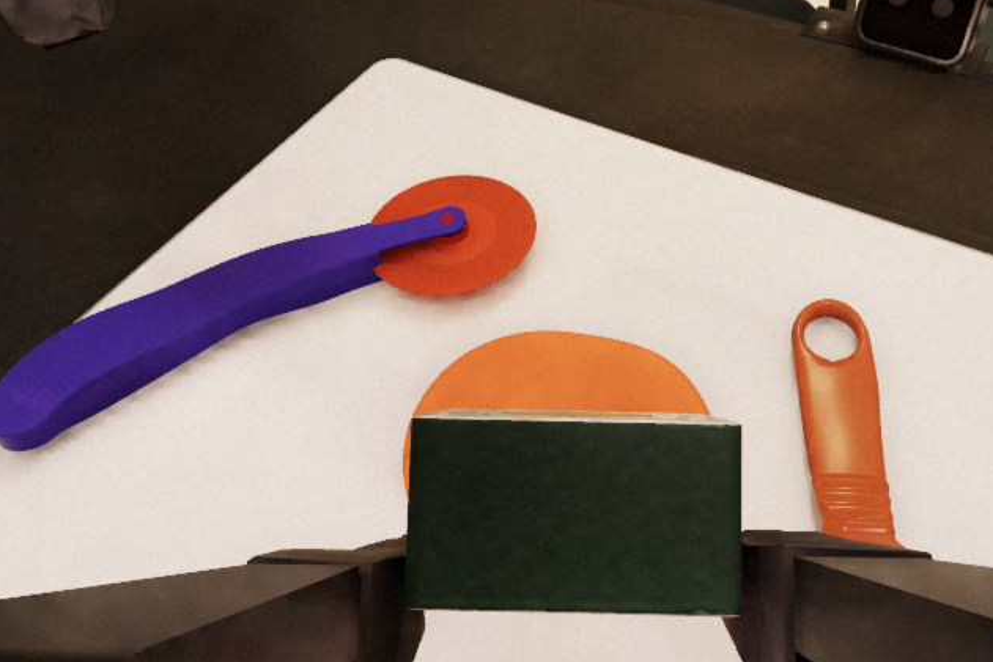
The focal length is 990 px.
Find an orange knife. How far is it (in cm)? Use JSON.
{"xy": [856, 494], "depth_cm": 26.9}
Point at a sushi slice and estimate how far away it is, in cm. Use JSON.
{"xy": [658, 546], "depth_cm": 10.5}
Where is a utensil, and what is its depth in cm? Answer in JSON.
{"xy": [416, 252], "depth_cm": 33.9}
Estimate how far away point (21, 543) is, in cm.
28.2
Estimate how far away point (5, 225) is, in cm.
38.1
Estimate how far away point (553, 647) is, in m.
0.252
